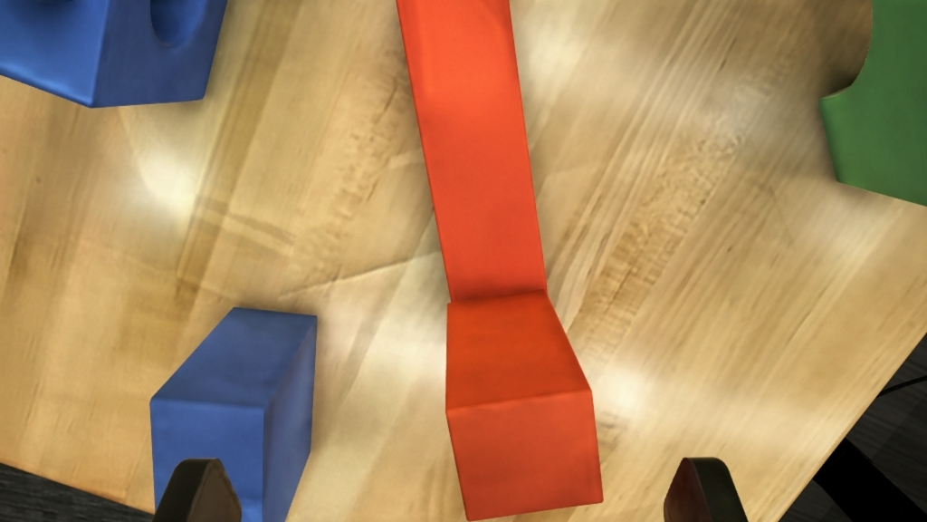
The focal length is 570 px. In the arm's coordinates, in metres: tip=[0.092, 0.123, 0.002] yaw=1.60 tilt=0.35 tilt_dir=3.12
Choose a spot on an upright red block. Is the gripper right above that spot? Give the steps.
Upright red block: pixel (526, 370)
Going straight down, the gripper lands at: (452, 274)
Error right in the picture: about 0.020 m
Error up in the picture: about -0.007 m
Picture right, in the arm's axes = (cos(yaw), sin(yaw)) = (cos(1.60), sin(1.60)) = (-0.029, 1.000)
Picture up, in the arm's axes = (-sin(yaw), cos(yaw)) = (-1.000, -0.029)
Move = error right * picture right + error up * picture up = 0.020 * (-0.029, 1.000) + (-0.007) * (-1.000, -0.029) = (0.006, 0.020) m
New position = tip + move = (0.092, 0.123) + (0.006, 0.020) = (0.098, 0.143) m
Length of the move = sqrt(0.006^2 + 0.020^2) = 0.021 m
Lined up (within 0.02 m)? 0.021 >= 0.02, so no
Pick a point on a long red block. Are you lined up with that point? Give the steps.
Long red block: pixel (480, 42)
Going straight down, the gripper lands at: (452, 274)
Error right in the picture: about 0.009 m
Error up in the picture: about 0.081 m
Picture right, in the arm's axes = (cos(yaw), sin(yaw)) = (cos(1.60), sin(1.60)) = (-0.029, 1.000)
Picture up, in the arm's axes = (-sin(yaw), cos(yaw)) = (-1.000, -0.029)
Move = error right * picture right + error up * picture up = 0.009 * (-0.029, 1.000) + 0.081 * (-1.000, -0.029) = (-0.081, 0.007) m
New position = tip + move = (0.092, 0.123) + (-0.081, 0.007) = (0.011, 0.130) m
Length of the move = sqrt((-0.081)^2 + 0.007^2) = 0.081 m
Lined up (within 0.02 m)? 0.081 >= 0.02, so no
